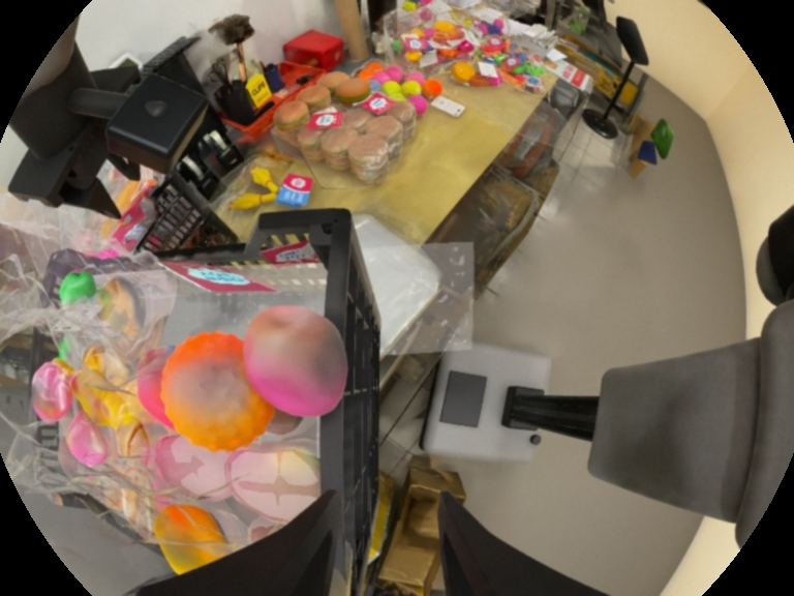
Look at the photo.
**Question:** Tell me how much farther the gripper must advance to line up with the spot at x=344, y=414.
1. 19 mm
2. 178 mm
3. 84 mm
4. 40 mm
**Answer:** 3.

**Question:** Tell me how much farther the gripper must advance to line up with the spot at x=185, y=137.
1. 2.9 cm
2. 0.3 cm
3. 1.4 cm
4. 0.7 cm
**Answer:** 1.

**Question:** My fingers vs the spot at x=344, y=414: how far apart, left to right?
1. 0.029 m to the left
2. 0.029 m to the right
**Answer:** 1.

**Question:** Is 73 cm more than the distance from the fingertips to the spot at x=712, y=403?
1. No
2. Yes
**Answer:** 2.

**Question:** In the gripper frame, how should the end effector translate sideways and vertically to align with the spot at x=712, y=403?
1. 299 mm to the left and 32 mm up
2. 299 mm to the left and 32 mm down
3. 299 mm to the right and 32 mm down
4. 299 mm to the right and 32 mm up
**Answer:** 3.

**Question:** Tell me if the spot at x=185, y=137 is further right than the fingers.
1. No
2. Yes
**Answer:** 1.

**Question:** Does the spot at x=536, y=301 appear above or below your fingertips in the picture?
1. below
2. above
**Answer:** 2.

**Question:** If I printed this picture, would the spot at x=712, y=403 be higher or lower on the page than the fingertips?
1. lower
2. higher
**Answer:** 2.

